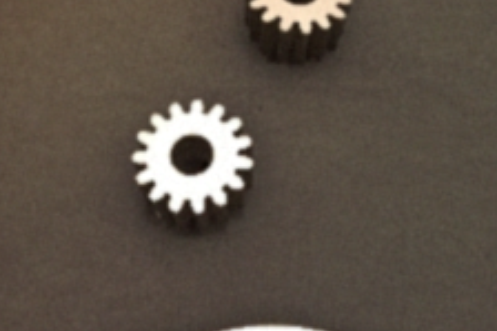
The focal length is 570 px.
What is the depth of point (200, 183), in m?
0.190
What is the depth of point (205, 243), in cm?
21.1
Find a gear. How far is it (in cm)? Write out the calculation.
Location: (196, 192)
Edge pixels: (135, 165), (252, 165)
Apparent size = 252 - 135 = 117 px
True size ≈ 4.1 cm
Distance from the camera = focal length * true size / apparent size = 570 * 4.1 / 117 = 20.0 cm
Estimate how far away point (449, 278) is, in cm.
20.9
